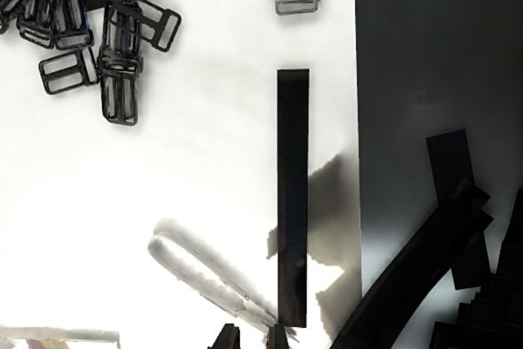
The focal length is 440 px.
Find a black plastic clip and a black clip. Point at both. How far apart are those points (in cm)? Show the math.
Black plastic clip: pixel (163, 24), depth: about 23.3 cm
Black clip: pixel (108, 74), depth: about 23.9 cm
Offset across the image: about 4.0 cm
Depth offset = 23.9 - 23.3 = 0.6 cm
Distance = sqrt(offset across the image^2 + depth offset^2) = sqrt(4.0^2 + 0.6^2) = 4.0 cm
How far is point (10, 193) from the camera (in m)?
0.28
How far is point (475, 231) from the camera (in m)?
0.22
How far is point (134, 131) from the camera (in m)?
0.25
